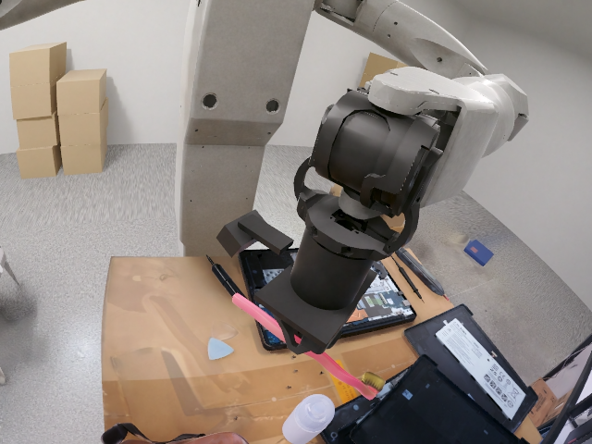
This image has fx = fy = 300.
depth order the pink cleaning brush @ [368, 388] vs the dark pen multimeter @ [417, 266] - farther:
dark pen multimeter
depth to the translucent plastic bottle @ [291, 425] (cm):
28.4
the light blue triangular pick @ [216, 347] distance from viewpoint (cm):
39.2
